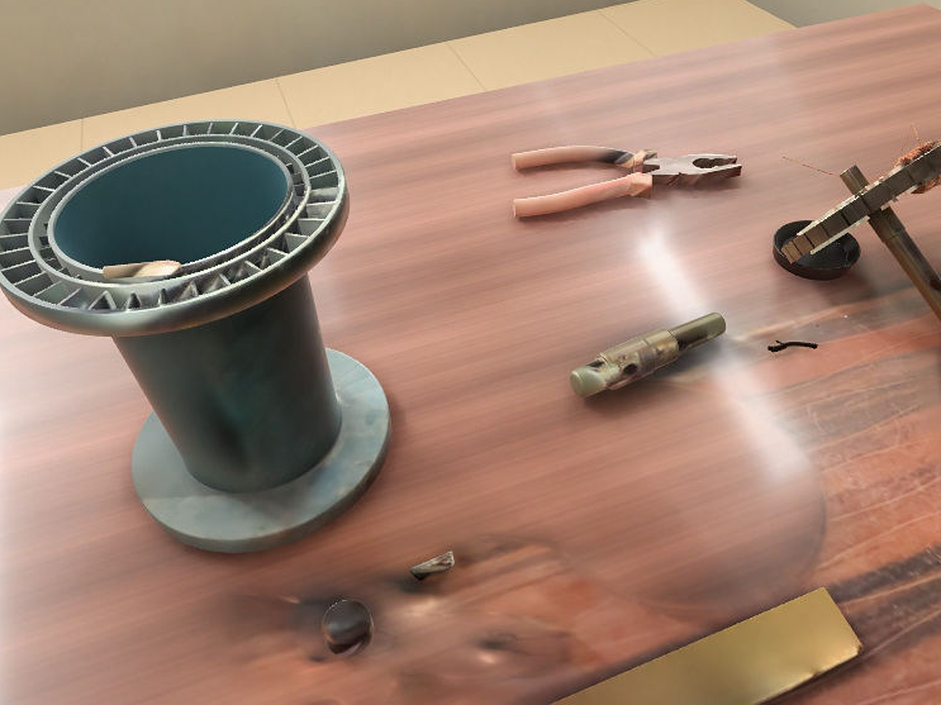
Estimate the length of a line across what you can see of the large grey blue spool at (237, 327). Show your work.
Real span ≈ 22.9 cm
Endpoints: (114, 139), (353, 504)
Span in the image = √((353 − 114)² + (504 − 139)²) = 436 px
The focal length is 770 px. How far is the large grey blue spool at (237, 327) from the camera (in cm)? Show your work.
Distance from the camera = focal length × real span / span in the image = 770 × 22.9 / 436 = 40.4 cm
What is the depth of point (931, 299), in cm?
51.1
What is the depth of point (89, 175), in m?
0.374
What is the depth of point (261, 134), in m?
0.402
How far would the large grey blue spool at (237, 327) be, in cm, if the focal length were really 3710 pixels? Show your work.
Distance from the camera = focal length × real span / span in the image = 3710 × 22.9 / 436 = 194.9 cm
